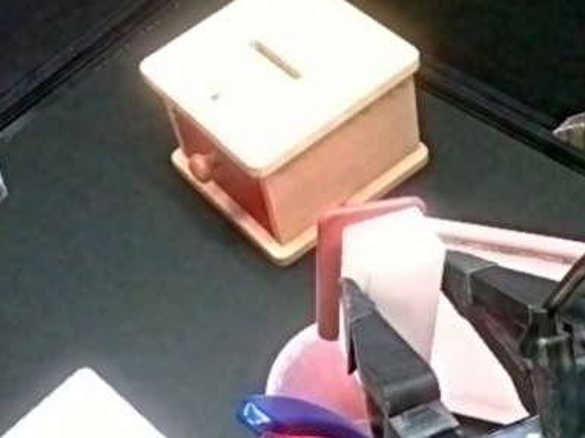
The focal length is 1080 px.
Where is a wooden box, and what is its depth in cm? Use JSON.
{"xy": [237, 94], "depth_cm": 75.8}
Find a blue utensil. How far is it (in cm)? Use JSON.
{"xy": [274, 408], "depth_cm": 55.6}
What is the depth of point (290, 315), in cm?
76.8
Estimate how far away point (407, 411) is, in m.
0.34
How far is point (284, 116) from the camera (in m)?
0.74
